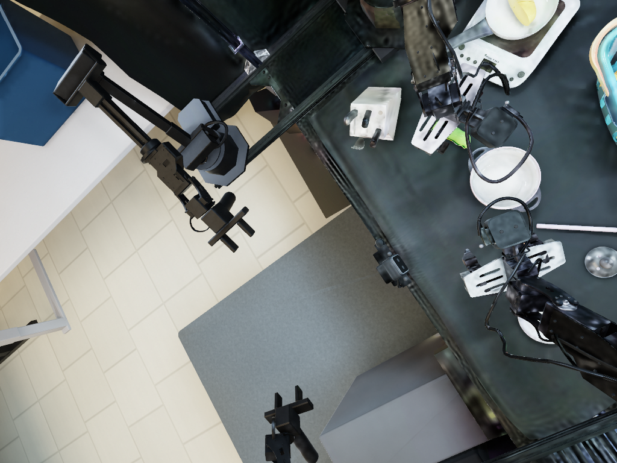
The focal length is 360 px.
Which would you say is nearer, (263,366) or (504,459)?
(504,459)

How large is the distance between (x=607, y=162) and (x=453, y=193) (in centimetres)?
26.3

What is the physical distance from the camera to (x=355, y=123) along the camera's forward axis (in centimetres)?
70.2

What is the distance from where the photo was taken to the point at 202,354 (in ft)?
6.146

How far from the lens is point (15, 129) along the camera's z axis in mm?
1122

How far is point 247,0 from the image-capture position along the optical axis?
0.732 meters

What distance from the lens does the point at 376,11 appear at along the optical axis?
2.307 feet

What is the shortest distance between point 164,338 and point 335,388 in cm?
99.1

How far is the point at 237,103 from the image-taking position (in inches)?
41.21

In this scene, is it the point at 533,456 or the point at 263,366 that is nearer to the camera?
the point at 533,456

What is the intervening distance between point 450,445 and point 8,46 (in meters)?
1.775

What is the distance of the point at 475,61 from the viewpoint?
0.705 m

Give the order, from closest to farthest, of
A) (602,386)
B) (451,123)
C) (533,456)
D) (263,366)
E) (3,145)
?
1. (602,386)
2. (451,123)
3. (533,456)
4. (3,145)
5. (263,366)

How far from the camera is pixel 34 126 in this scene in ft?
3.773

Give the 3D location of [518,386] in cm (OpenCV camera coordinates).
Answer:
(41.0, 30.3, 69.9)

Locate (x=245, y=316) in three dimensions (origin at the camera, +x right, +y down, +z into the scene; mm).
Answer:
(-314, 422, 1783)

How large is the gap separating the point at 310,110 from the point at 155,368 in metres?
1.766
